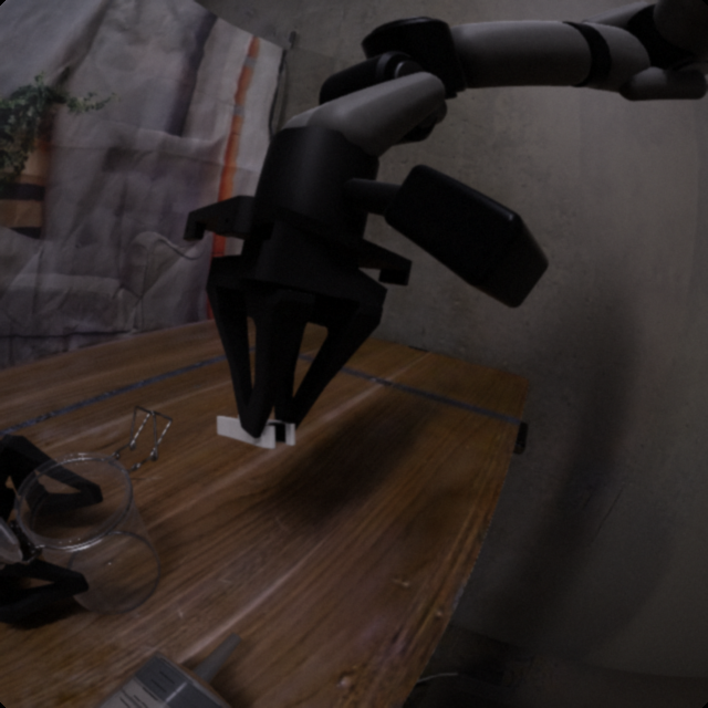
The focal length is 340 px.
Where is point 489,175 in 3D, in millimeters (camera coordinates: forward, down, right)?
(581, -356, 270)

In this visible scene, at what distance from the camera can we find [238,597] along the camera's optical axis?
6.79 inches

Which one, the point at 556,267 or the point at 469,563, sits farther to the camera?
the point at 556,267

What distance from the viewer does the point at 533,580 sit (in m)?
0.681

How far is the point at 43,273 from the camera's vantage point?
44.4 cm

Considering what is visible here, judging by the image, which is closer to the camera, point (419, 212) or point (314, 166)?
point (419, 212)

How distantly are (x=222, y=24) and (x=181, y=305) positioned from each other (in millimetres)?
753

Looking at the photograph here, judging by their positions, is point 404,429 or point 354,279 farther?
point 404,429

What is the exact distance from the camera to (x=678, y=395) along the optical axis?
17.74 inches

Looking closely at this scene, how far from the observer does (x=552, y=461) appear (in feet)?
2.047

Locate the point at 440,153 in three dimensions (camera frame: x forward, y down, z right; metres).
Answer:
(0.621, -0.424, 0.183)

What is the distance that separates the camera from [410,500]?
0.285 m

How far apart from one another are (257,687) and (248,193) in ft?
3.099

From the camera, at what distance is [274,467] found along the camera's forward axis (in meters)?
0.313

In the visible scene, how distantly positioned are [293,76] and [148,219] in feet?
2.001

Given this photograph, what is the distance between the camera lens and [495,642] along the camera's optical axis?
76.2cm

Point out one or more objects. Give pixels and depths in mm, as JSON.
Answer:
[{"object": "clear jar", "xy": [110, 551], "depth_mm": 130}, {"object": "white clothespin", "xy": [268, 440], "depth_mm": 158}]

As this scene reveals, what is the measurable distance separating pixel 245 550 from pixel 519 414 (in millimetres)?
418
